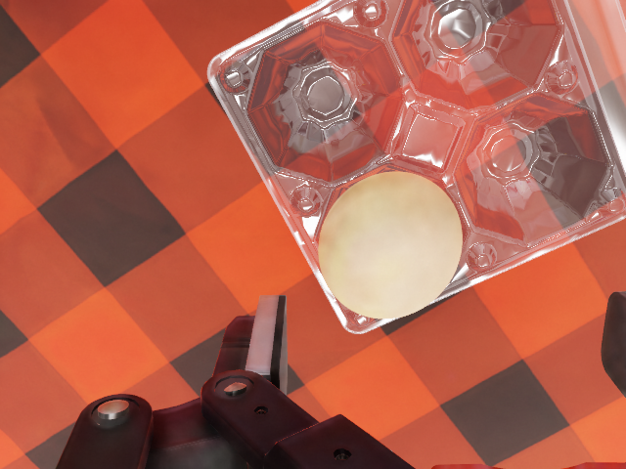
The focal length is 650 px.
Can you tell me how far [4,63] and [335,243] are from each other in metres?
0.136

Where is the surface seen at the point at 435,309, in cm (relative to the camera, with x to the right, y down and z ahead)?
(4.9, 3.0, 25.8)

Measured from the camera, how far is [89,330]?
262 mm

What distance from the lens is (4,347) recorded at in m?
0.264

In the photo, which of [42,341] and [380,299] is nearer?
[380,299]

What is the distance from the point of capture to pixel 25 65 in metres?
0.226

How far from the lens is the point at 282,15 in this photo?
0.220 metres

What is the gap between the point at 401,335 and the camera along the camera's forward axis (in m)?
0.262

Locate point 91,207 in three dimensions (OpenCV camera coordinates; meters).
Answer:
(-0.084, -0.010, 0.244)

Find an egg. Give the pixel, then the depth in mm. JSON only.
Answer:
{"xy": [400, 248], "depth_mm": 180}

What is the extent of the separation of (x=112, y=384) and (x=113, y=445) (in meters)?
0.183

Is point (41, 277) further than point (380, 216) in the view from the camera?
Yes

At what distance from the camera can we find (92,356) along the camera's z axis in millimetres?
266

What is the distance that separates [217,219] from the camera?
0.246 m

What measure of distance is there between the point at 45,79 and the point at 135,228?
6.2 centimetres

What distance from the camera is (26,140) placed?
0.772 feet

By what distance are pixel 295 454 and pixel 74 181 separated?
181 mm

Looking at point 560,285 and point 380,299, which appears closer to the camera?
point 380,299
